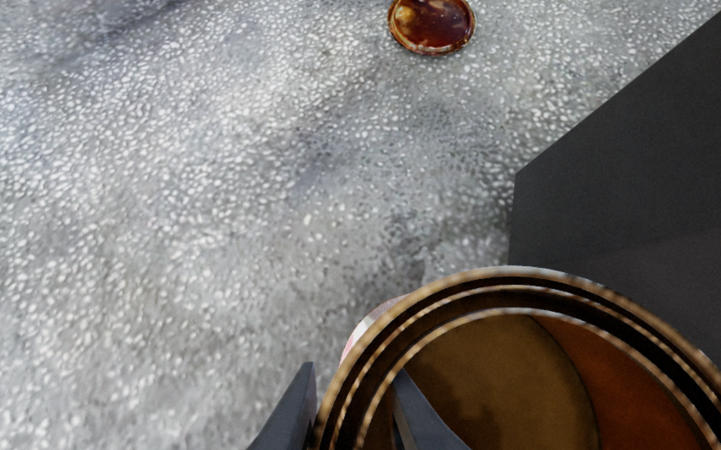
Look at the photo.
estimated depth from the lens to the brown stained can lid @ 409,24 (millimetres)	372
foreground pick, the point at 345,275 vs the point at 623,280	point at 623,280
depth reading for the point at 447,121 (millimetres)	343
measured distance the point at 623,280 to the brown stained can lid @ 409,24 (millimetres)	350
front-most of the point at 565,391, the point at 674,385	point at 674,385
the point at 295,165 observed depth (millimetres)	325
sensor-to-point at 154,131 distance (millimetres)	331
